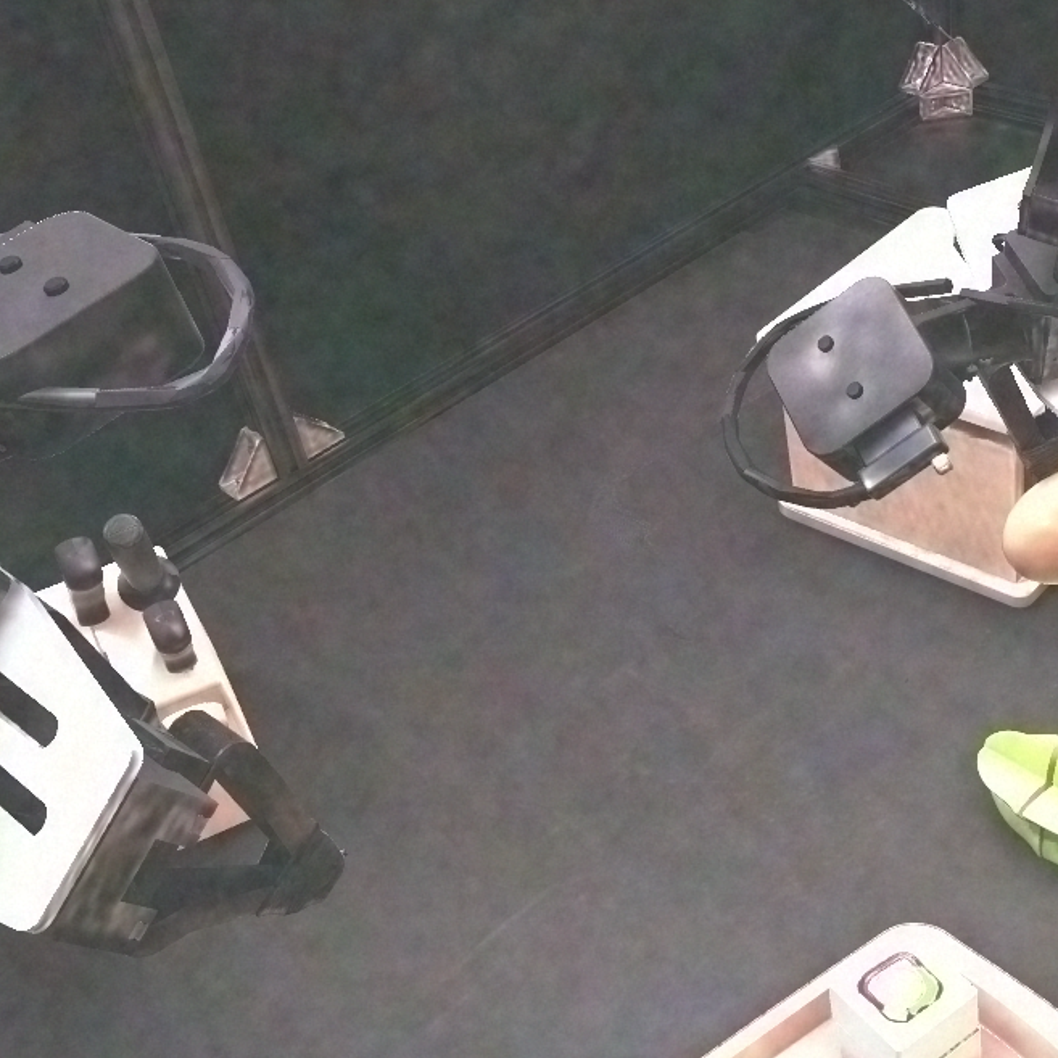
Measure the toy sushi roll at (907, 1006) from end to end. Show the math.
Actual size ≈ 4.3 cm
Endpoints: (859, 958), (950, 1049)
Apparent size = √((950 − 859)² + (1049 − 958)²) = 129 px
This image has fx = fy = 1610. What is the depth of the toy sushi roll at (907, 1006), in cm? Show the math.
Depth = focal length × actual size ÷ apparent size = 1610 × 4.3 ÷ 129 = 53.7 cm
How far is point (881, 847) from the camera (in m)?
0.66
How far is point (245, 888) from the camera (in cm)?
39.0
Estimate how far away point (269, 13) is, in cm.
82.2
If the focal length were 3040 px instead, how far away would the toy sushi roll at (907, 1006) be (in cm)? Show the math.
Depth = focal length × actual size ÷ apparent size = 3040 × 4.3 ÷ 129 = 101.3 cm
